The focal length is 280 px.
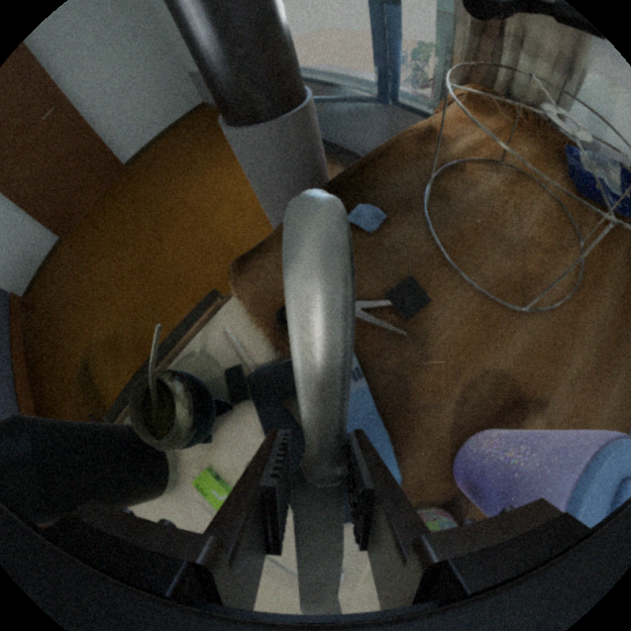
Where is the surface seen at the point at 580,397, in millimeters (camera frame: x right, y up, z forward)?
(382, -118, 255)

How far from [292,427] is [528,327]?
0.35 meters

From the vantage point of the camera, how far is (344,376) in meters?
0.08

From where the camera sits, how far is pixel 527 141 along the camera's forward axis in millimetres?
419

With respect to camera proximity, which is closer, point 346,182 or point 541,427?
point 541,427

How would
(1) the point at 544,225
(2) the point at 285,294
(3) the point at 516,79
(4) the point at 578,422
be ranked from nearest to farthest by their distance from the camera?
1. (2) the point at 285,294
2. (4) the point at 578,422
3. (1) the point at 544,225
4. (3) the point at 516,79

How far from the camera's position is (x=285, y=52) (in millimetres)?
276

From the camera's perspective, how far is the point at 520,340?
30.4cm

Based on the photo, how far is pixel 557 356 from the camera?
284 mm

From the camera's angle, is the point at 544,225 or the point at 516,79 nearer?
the point at 544,225

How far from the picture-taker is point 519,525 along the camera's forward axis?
0.02 meters

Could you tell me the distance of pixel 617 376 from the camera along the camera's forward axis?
24.4 cm

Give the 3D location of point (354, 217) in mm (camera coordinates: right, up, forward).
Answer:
(59, 149, 400)

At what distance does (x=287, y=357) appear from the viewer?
0.35 meters

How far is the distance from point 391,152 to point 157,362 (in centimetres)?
57.8

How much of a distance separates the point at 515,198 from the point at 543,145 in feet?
0.88

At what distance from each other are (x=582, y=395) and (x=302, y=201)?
1.488 ft
